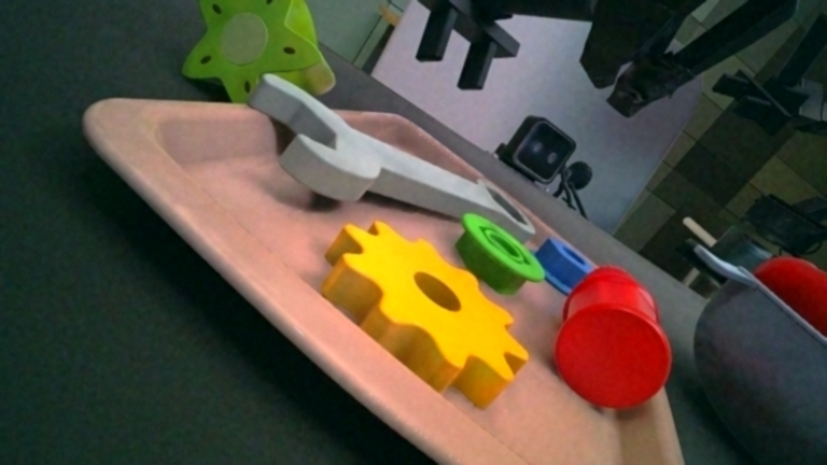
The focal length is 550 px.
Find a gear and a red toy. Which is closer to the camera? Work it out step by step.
Gear: at (409, 313), depth ~ 11.2 cm
Red toy: at (596, 351), depth ~ 15.3 cm
Comparison: 11.2 < 15.3
Closer to the camera: gear
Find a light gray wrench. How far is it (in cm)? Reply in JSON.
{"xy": [349, 170], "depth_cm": 14.1}
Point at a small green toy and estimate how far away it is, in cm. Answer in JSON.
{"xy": [502, 275], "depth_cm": 17.9}
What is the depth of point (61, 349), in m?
0.073
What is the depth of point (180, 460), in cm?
7.0
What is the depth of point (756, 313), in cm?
20.4
